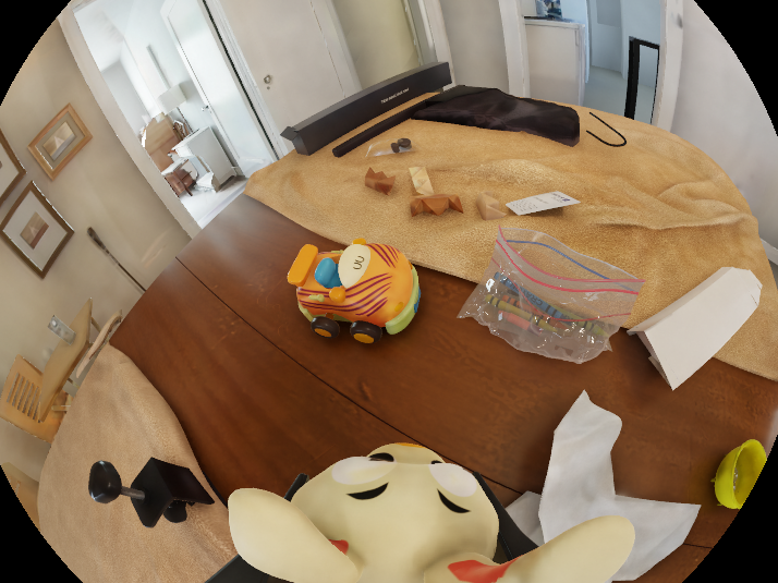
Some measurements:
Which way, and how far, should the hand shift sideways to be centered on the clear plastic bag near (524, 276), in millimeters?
102 right

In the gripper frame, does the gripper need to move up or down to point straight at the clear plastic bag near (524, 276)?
up

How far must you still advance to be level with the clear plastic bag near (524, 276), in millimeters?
129

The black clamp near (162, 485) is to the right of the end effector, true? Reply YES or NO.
NO

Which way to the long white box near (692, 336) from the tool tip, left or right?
right

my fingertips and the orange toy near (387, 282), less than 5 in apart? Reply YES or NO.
NO

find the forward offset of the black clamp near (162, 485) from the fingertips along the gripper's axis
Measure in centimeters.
5.8

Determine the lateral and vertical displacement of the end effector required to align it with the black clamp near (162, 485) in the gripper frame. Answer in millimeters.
181 left and 105 down

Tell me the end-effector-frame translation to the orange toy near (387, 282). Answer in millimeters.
1 right, 46 up and 173 forward

